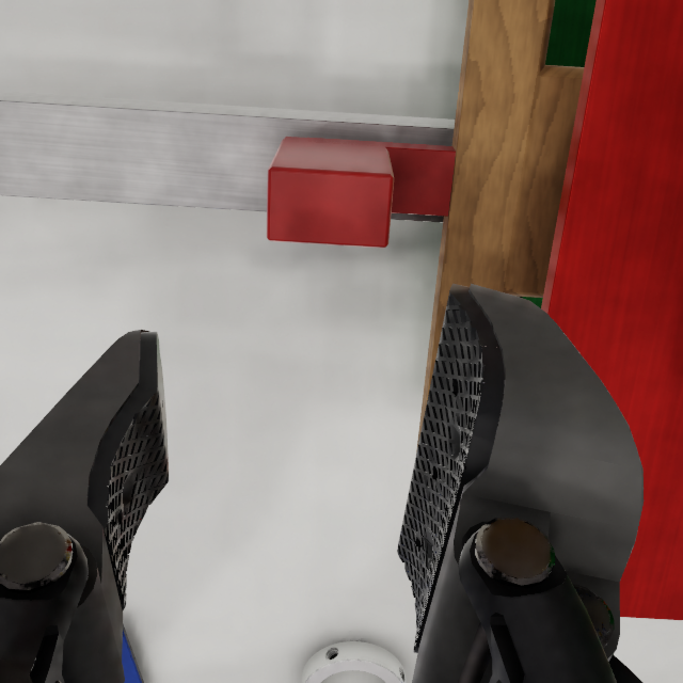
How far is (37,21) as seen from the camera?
0.797ft

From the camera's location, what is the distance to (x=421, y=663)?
10.0 cm

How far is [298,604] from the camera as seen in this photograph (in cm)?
34.1

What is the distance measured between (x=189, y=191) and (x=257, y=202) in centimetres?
1.8

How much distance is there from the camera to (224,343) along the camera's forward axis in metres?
0.288

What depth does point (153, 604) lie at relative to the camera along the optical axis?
34.2cm

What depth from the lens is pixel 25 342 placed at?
0.289 m

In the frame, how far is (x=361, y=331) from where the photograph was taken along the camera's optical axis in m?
0.285

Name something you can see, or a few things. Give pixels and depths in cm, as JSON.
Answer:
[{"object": "white ring", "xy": [368, 663], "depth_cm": 33.9}]

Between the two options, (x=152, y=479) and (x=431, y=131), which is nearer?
(x=152, y=479)

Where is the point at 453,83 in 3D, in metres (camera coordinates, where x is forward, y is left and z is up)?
(0.249, -0.036, 0.083)

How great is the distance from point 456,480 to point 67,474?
4.9cm

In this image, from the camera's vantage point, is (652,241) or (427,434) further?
(652,241)

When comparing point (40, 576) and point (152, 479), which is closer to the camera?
point (40, 576)

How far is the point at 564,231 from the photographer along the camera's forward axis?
15.4cm

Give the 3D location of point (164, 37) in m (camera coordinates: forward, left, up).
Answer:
(0.244, 0.056, 0.096)

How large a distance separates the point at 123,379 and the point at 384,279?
0.581ft

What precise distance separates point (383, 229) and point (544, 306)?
0.038 metres
